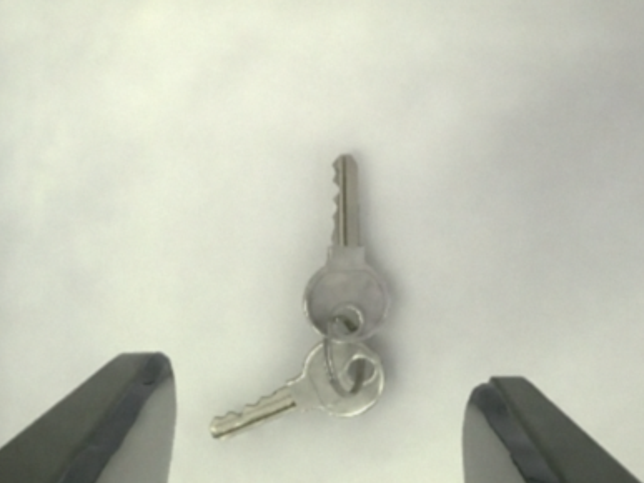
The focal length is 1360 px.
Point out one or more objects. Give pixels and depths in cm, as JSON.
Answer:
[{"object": "silver keys", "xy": [345, 272], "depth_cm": 24.6}]

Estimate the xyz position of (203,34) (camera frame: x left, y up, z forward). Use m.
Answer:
(0.022, 0.038, 0.246)

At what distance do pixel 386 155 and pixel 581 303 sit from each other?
0.045m

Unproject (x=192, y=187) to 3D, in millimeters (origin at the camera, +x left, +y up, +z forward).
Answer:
(24, 10, 249)

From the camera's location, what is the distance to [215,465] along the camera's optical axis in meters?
0.255

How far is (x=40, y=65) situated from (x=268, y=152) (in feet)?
0.147

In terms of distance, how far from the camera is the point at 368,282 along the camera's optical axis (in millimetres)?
246

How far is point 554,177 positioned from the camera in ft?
0.814

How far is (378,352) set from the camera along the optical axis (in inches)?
9.93

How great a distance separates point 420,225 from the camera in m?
0.250

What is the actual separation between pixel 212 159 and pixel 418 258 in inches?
1.66

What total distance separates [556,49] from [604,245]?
0.121 ft

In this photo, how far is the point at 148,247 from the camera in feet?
0.823

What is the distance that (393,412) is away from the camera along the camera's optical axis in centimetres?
25.3

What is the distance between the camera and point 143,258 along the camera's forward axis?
251 mm
